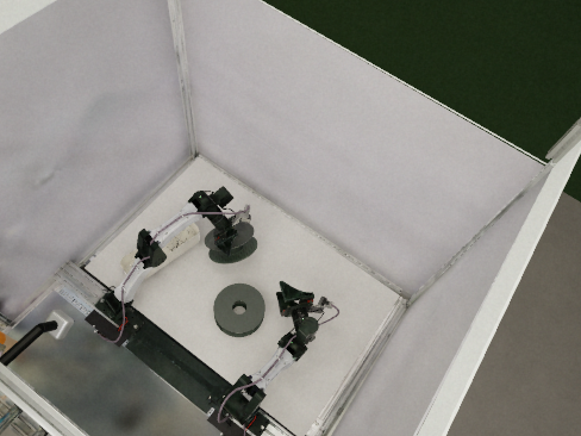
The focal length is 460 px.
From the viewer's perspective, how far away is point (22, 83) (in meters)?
1.258

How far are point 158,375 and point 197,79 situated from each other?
113.7 cm

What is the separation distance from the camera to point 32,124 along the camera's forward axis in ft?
4.473

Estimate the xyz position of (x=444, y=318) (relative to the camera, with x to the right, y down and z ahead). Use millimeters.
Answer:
(389, 254, 1158)

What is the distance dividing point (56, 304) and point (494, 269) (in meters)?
1.588

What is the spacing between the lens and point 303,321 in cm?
146.7

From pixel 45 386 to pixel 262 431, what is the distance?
31.26 inches

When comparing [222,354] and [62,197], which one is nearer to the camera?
[62,197]

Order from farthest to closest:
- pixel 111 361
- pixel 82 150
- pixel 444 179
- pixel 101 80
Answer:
pixel 111 361
pixel 82 150
pixel 101 80
pixel 444 179

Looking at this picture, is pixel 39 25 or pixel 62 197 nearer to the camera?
pixel 39 25

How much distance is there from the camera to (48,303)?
5.914ft

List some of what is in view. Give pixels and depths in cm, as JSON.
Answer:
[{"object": "dark grey spool", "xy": [252, 305], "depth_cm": 181.1}]

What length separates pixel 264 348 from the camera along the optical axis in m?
1.802

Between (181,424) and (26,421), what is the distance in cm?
52.8

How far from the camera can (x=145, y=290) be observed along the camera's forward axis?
1867 millimetres

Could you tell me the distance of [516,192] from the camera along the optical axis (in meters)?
1.271

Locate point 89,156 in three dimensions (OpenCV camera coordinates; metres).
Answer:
(-0.709, -0.216, 1.656)

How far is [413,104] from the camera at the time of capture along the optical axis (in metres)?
1.272
